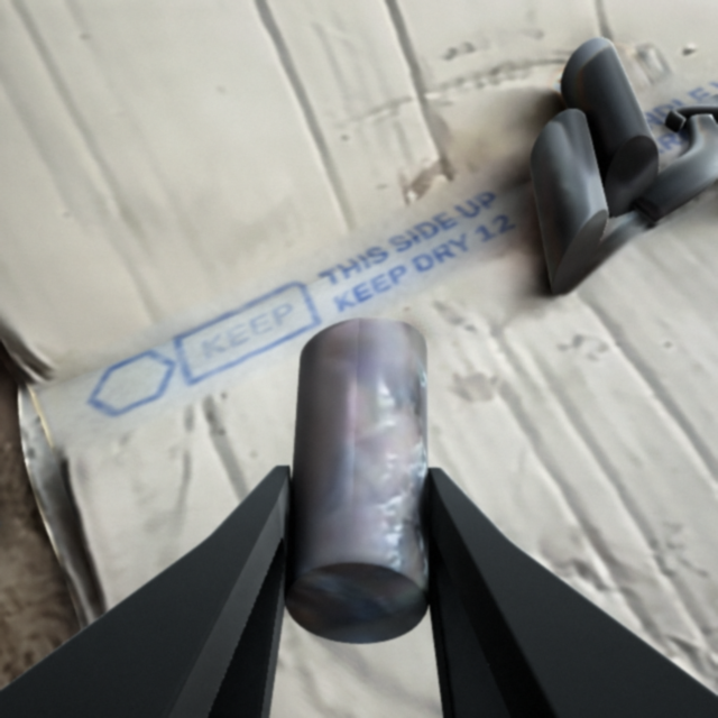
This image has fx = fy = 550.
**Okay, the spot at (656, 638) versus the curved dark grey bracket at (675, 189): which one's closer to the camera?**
spot at (656, 638)

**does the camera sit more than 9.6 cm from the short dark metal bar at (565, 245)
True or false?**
true

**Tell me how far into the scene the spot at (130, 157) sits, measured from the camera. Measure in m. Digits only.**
0.201

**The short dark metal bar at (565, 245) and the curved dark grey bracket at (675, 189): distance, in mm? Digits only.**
58

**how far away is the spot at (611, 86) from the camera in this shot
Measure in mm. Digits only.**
209

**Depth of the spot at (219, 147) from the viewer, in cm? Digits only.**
20.8

